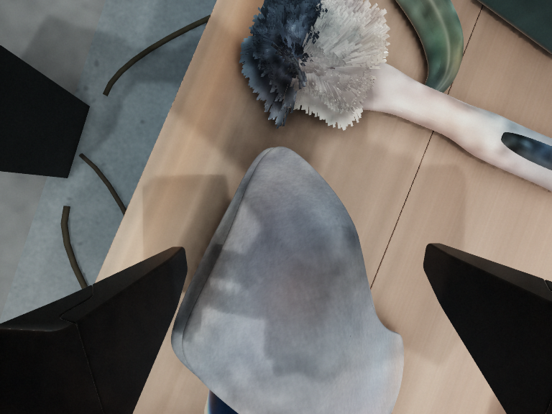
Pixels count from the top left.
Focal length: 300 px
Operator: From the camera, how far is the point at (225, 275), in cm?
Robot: 13.0 cm
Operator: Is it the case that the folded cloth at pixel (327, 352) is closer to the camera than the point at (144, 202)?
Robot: Yes
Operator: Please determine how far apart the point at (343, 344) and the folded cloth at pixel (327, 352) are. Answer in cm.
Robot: 1.0 cm
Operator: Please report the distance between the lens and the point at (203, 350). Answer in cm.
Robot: 12.7 cm
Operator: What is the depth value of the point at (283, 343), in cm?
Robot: 12.0 cm
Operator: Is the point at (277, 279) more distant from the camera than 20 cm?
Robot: No
